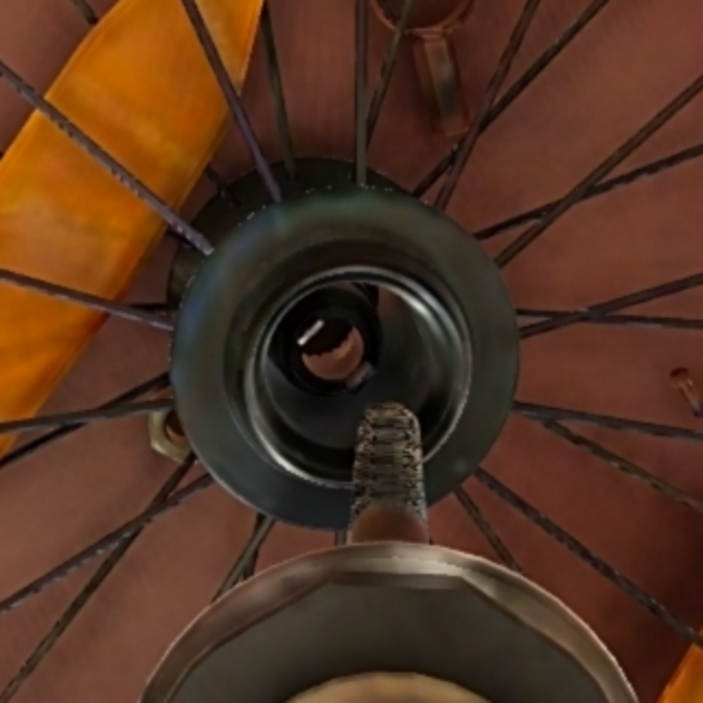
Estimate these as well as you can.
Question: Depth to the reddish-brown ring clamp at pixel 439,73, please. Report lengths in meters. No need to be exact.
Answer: 0.31 meters

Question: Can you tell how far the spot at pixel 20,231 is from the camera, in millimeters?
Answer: 283 millimeters

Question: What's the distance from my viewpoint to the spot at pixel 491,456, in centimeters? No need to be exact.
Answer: 34 centimeters

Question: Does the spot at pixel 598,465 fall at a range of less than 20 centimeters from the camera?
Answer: no

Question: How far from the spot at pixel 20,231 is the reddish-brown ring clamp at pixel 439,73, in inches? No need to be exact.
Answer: 3 inches

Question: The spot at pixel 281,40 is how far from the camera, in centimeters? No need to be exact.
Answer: 32 centimeters

